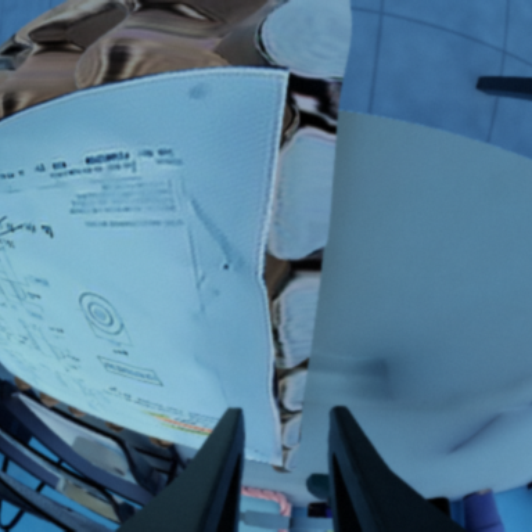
* **pre-approach gripper alignment for the technical drawing sheet seen at (158, 311):** left 4.3 centimetres, then up 3.2 centimetres
* **the black mesh document tray seen at (139, 466) up/down from approach axis (gripper frame):** down 24.7 centimetres
* **fingertips to the spot at pixel (10, 198):** 13.0 centimetres
* **end effector tip to the spot at pixel (86, 389) distance:** 15.6 centimetres
* **sideways and up-down fingertip shift to the spot at pixel (291, 56):** right 0.2 centimetres, then up 10.4 centimetres
